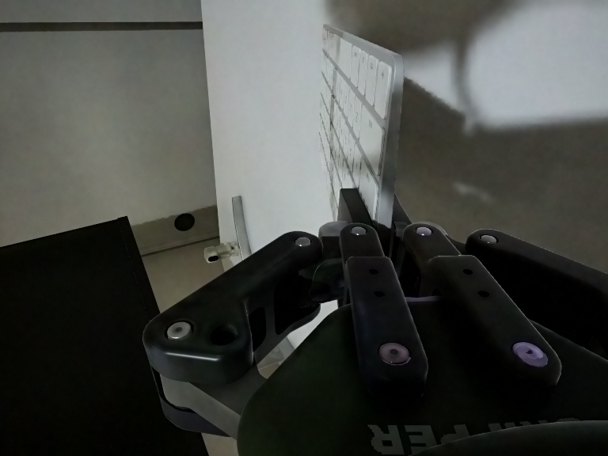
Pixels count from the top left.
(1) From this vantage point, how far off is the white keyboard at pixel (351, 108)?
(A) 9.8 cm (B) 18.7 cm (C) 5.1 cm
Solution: (B)
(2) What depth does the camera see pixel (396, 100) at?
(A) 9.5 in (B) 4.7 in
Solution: (B)
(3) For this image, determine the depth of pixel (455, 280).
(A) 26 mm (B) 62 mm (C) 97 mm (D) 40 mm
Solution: (C)
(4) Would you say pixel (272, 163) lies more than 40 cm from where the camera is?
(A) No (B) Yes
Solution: (B)
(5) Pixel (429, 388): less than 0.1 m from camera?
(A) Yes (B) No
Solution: (A)
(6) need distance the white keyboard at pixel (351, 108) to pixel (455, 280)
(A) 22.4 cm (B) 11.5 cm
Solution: (B)
